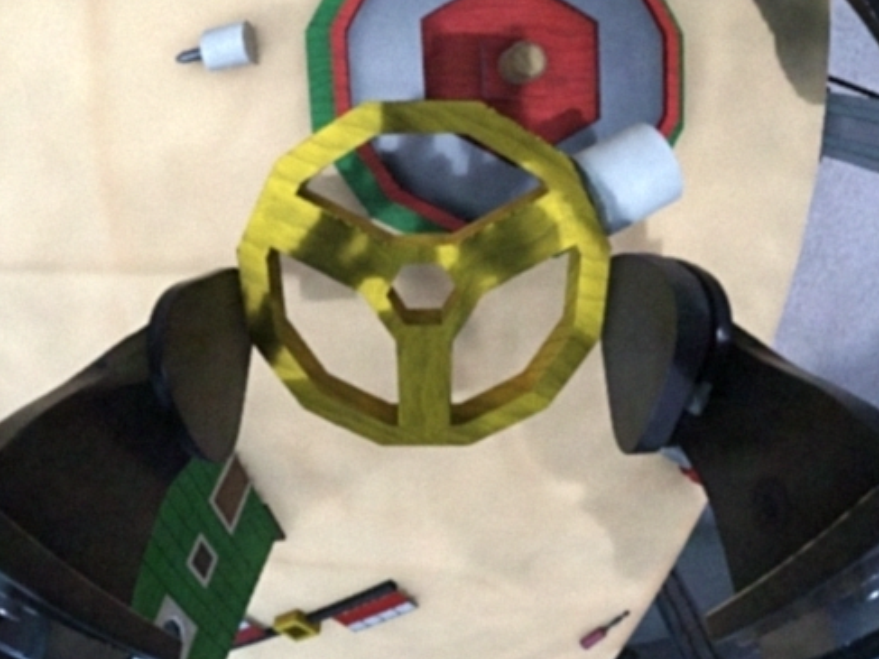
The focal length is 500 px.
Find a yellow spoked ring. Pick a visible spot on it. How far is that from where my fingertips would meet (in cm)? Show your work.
Where the fingertips would meet: at (422, 275), depth ≈ 11.7 cm
Yellow spoked ring: at (347, 253), depth ≈ 10.6 cm
Ahead = object depth − fingertip depth = 10.6 − 11.7 = -1.1 cm
Right of the fingertips ≈ -1.6 cm
Down from the fingertips ≈ -0.4 cm
Distance = √(ahead² + right² + down²) = √((-1.1)² + (-1.6)² + (-0.4)²) = 2.0 cm
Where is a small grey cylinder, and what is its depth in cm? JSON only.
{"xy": [224, 49], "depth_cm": 17.8}
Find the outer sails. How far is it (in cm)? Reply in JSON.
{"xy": [363, 605], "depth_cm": 33.0}
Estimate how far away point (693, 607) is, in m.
0.650
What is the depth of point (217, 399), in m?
0.096
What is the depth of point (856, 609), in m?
0.039
